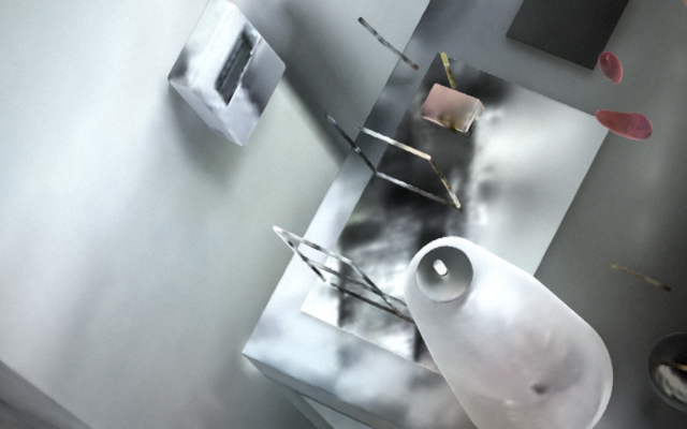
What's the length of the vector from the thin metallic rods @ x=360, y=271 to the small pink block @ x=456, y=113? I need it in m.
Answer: 0.17
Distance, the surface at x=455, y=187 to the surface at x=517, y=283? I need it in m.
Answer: 0.20
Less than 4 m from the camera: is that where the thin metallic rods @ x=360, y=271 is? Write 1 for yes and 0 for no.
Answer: 1
